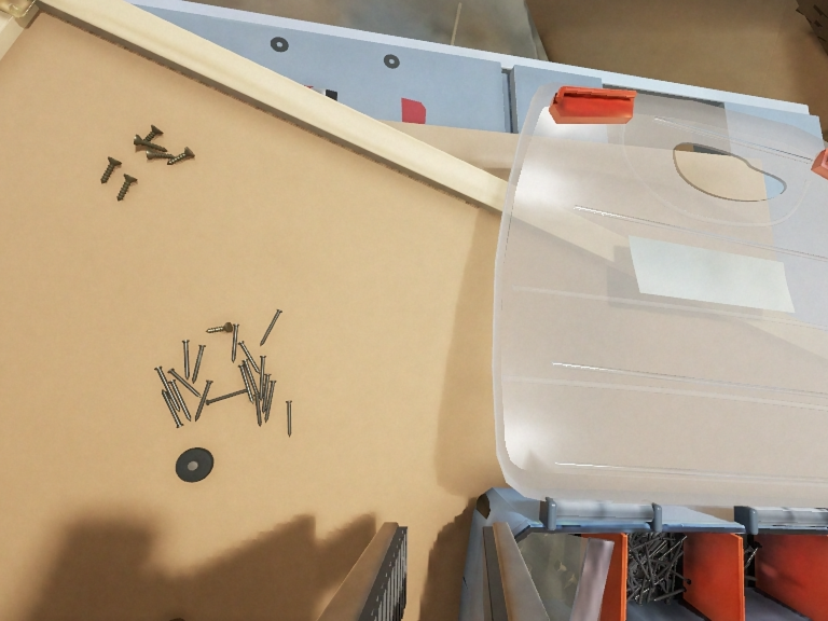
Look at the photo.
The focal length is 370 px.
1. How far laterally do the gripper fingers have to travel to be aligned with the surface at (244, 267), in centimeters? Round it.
Left: 11cm
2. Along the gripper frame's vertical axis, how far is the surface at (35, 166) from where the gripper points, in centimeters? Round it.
Up: 15cm
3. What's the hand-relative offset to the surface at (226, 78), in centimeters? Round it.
Left: 12cm, then up: 20cm, then forward: 6cm
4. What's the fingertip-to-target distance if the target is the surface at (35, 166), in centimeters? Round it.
25cm
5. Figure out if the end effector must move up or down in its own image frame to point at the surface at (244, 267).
Up
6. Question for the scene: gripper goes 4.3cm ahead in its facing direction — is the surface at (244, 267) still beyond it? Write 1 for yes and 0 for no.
1
